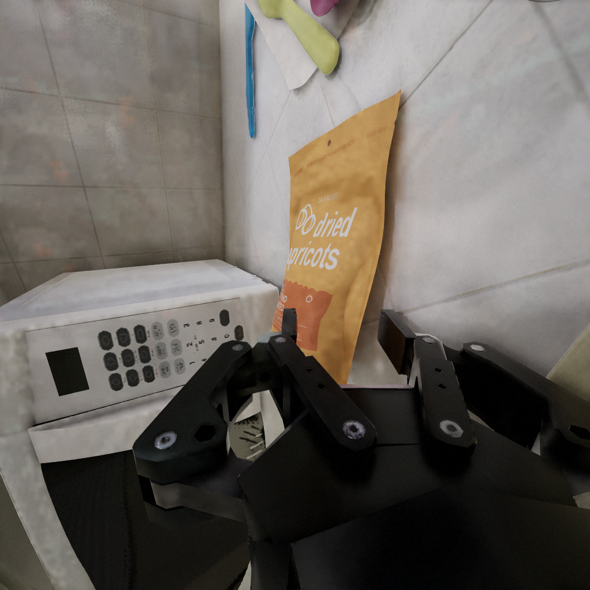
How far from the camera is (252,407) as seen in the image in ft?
0.950

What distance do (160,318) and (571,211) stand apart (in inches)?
10.22

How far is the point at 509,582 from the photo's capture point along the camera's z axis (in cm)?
3.0

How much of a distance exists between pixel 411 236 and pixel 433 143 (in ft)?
0.156

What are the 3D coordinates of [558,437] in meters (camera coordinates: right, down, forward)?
(0.074, 0.040, 0.076)

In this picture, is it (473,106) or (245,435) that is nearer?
(473,106)

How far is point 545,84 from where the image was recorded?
0.099 m

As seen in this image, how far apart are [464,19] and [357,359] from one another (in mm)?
202

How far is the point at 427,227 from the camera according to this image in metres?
0.148

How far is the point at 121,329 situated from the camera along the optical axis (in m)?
0.222

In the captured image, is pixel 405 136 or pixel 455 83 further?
pixel 405 136

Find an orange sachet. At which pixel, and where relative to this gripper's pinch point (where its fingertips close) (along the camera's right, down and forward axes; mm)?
[325, 260], offset (-5, -41, 18)

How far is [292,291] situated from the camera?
0.708 feet

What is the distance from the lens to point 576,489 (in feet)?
0.227

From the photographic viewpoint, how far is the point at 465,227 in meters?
0.131

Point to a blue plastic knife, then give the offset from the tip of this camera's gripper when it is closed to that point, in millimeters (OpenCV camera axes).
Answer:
(249, 63), offset (-77, -278, 136)

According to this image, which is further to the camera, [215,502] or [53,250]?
[53,250]

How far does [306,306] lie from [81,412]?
0.671 ft

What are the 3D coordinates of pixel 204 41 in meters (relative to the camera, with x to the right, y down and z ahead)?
(-0.129, -0.361, 0.387)
